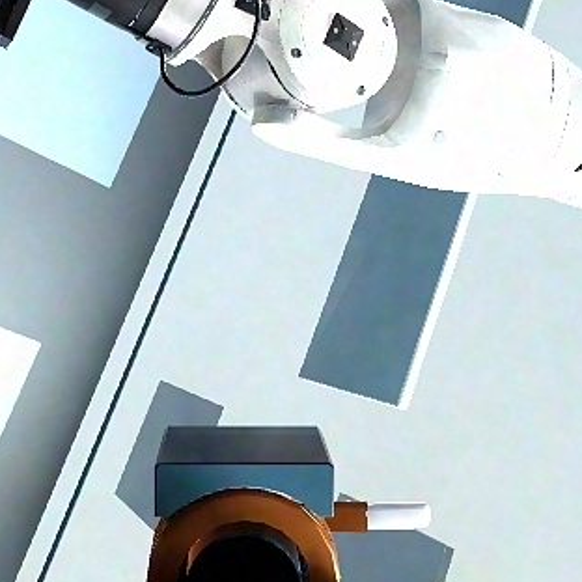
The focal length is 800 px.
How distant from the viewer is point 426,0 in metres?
0.463

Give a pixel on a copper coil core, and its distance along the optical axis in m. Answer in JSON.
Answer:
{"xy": [215, 498], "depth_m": 0.105}

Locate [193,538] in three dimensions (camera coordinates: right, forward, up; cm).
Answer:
(-1.3, 10.5, -3.1)

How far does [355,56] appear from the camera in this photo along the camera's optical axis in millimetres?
434

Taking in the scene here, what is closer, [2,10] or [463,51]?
[2,10]

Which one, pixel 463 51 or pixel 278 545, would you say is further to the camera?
pixel 463 51

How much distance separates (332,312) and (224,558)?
1054mm

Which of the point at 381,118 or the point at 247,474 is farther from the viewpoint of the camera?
the point at 381,118

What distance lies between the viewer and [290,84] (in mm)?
429

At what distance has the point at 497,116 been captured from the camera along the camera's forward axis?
1.524 ft

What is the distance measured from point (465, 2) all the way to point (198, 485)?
47.29 inches

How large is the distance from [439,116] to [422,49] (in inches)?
1.60

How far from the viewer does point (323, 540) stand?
107 millimetres

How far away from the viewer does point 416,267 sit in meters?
1.034

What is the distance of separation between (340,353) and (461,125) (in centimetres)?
66.8

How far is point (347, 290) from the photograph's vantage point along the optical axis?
1147 millimetres

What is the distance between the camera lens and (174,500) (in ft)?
0.339

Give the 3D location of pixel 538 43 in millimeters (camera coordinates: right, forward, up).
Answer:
(148, 480, 149)
